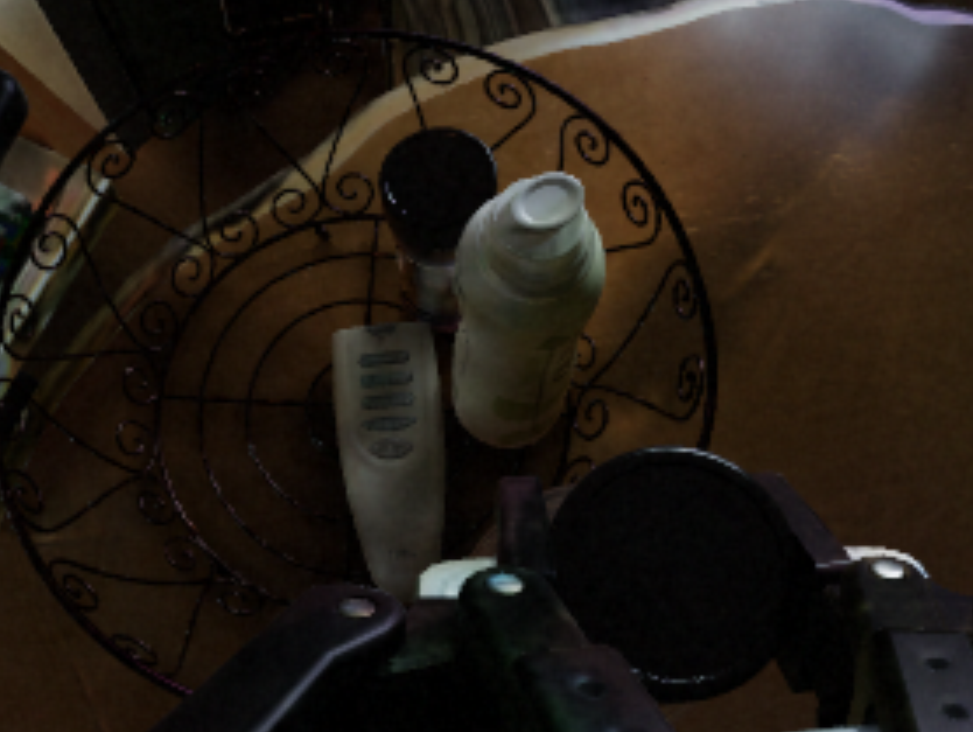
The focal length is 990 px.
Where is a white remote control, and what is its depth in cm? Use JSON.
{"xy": [393, 523], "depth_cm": 44.2}
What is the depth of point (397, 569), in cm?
43.6
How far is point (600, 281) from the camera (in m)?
0.331
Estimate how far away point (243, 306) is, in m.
0.510
